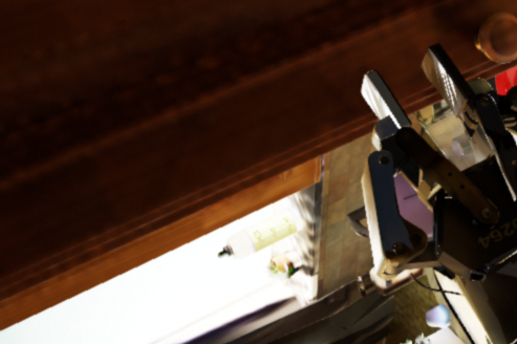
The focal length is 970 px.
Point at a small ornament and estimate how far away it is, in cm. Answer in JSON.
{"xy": [282, 269], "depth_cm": 239.1}
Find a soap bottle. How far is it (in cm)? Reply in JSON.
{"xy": [292, 224], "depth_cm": 225.7}
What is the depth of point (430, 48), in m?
0.530
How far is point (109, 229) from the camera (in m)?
0.501
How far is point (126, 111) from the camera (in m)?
0.506
